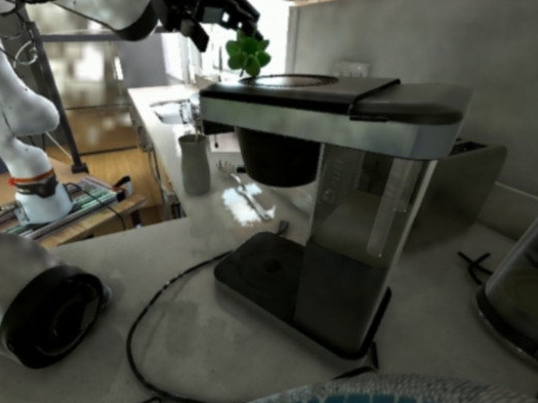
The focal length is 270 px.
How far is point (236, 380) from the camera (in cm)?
36.5
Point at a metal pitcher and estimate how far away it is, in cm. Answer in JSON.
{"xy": [190, 170], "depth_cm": 76.1}
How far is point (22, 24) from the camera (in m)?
0.678
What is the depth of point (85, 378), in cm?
37.2
